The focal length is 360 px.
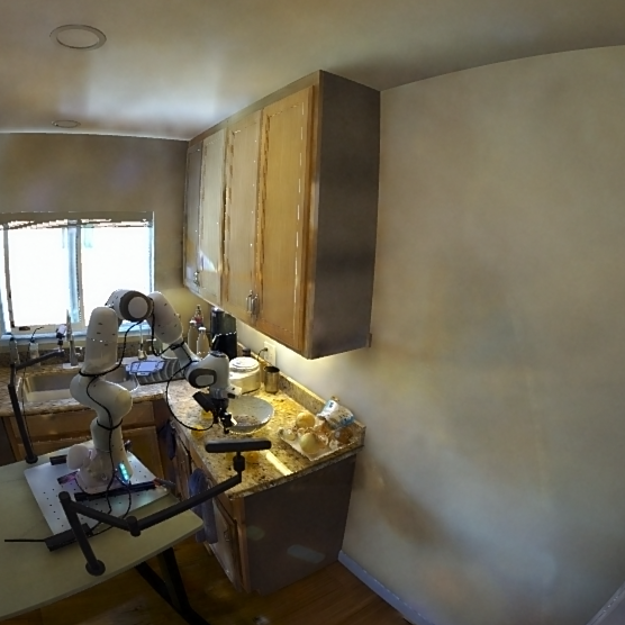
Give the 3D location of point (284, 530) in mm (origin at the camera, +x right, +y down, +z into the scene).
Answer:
(-118, 1013, 1473)

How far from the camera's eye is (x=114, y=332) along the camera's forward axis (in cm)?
103.8

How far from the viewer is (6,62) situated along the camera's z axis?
680 mm

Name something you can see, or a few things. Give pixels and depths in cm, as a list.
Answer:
- cabinet door (273,318): 145.3 cm

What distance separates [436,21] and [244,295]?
4.396ft

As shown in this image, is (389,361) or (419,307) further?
(389,361)

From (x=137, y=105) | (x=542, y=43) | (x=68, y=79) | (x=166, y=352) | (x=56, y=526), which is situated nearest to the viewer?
(x=542, y=43)

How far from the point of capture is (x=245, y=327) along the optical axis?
2.424 metres

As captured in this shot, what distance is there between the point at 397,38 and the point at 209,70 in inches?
26.64

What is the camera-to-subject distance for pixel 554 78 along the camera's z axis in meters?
0.705

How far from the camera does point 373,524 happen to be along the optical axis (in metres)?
1.573

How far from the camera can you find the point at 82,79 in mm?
973

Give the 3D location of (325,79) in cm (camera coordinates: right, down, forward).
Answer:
(5.1, -80.8, 107.6)

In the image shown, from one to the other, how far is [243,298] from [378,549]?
56.57 inches

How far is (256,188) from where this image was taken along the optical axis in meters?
1.445

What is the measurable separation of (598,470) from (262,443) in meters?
0.967

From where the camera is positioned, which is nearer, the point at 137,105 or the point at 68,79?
the point at 68,79

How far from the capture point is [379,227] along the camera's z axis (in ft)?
4.476
